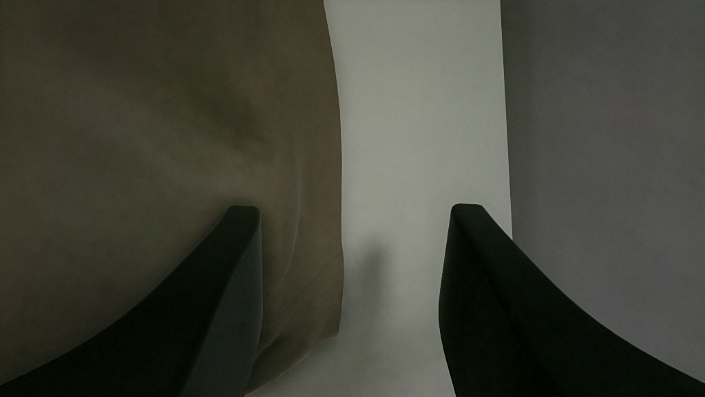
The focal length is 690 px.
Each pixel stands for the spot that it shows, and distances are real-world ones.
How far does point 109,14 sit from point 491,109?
94 mm

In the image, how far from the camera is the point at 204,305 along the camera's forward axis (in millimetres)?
85

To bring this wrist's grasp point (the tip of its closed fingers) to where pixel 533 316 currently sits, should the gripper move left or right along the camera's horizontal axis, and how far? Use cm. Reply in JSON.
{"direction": "right", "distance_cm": 2.3}

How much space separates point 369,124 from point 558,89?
5.1 cm

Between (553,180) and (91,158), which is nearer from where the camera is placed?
(91,158)

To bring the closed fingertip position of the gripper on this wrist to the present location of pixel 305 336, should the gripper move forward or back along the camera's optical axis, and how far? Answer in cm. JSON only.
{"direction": "forward", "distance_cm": 2.1}

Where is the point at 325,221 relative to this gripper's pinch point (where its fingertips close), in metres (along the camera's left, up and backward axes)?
(0.005, 0.003, -0.024)

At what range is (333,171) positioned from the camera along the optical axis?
0.482 feet

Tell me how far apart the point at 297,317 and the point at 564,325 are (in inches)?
2.82

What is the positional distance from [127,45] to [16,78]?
17mm

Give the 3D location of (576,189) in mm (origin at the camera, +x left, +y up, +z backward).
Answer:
(-56, 2, -173)

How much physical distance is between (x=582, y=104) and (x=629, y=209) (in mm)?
27

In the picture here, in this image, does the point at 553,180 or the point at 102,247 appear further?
the point at 553,180

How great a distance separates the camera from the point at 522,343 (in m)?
0.078

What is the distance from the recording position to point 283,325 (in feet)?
0.458

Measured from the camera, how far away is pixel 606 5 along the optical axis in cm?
14.6

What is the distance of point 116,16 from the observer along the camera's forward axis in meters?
0.105

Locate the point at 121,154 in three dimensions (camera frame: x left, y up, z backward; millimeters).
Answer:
(38, 7, -112)

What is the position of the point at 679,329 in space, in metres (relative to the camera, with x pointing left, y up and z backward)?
(-0.075, -0.030, -0.158)

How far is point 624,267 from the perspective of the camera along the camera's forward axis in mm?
167

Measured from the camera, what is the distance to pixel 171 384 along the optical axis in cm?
6.7

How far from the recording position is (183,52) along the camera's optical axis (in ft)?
0.366

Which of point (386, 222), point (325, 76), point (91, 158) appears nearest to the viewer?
point (91, 158)

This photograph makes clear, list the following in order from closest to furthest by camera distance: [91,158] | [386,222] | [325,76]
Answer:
1. [91,158]
2. [325,76]
3. [386,222]

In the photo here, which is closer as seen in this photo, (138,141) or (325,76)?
(138,141)

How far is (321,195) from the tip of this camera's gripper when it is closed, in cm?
2.3
